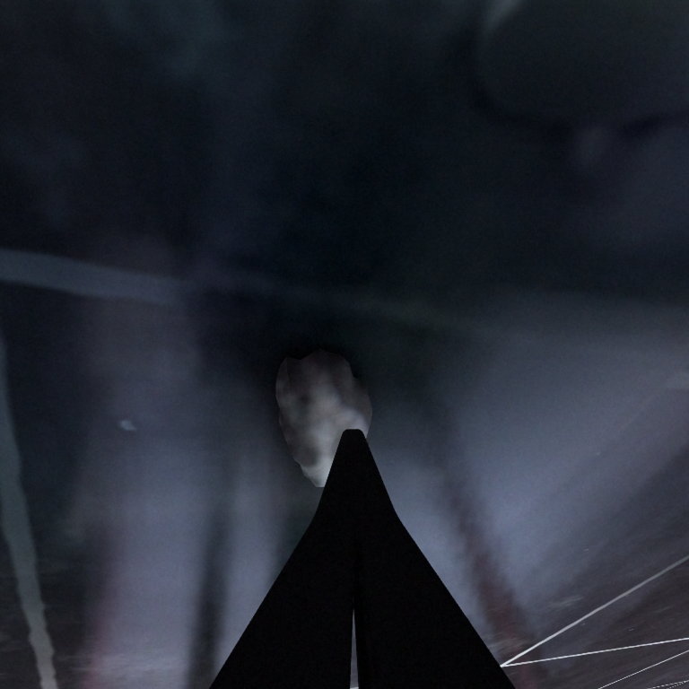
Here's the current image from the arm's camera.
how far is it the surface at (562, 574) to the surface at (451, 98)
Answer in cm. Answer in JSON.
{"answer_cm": 30.9}

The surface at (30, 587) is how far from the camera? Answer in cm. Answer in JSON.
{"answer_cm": 17.0}

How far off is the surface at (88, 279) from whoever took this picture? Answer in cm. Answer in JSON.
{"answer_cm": 9.1}

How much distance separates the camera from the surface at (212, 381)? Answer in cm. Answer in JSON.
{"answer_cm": 11.6}

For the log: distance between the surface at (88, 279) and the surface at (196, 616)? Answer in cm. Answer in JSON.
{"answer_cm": 20.0}

